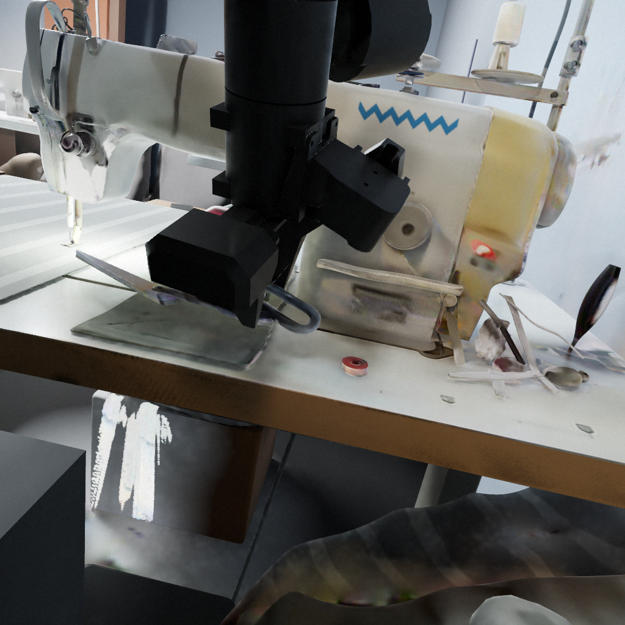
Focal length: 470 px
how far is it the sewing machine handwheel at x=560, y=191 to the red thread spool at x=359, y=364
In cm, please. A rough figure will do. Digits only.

23

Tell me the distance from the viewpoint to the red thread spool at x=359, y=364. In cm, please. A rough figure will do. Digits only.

36

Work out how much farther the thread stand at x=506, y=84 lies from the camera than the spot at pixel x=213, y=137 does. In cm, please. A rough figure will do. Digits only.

23

